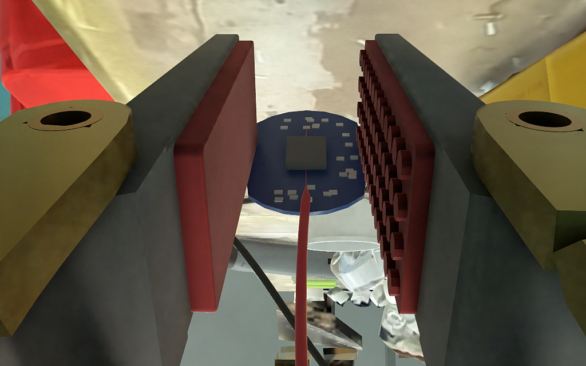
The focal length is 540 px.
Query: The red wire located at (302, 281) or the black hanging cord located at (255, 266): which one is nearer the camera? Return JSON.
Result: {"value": "red wire"}
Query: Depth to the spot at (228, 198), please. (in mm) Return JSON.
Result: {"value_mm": 73}
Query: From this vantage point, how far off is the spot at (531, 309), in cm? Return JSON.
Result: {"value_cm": 4.6}
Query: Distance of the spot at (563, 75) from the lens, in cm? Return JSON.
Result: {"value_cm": 13.9}
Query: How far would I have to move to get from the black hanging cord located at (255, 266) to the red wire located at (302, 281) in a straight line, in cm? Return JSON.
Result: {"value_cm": 26.9}
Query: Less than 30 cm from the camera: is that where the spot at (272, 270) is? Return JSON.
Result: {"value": false}
